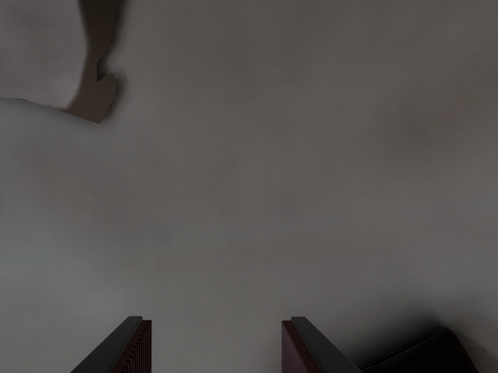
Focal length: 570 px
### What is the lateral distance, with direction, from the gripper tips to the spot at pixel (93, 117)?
5.0 cm to the left

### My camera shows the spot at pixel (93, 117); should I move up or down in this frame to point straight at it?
up

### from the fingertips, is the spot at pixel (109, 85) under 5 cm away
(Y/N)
N

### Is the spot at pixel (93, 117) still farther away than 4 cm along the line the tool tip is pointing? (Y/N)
Y

